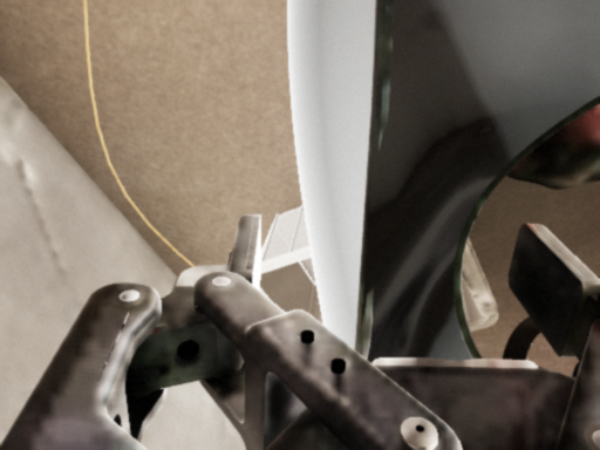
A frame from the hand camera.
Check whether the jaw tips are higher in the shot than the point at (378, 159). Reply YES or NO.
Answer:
NO
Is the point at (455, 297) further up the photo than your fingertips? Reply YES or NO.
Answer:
NO
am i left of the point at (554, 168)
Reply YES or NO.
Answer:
YES
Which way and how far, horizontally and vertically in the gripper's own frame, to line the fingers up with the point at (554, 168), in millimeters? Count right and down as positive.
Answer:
[183, 60]
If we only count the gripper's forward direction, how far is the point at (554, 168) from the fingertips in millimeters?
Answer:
249
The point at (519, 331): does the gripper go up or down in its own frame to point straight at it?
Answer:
down
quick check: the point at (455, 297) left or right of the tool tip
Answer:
right
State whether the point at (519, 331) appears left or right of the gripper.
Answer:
right
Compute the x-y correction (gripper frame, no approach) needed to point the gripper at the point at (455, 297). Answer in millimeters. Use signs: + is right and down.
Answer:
[36, 39]
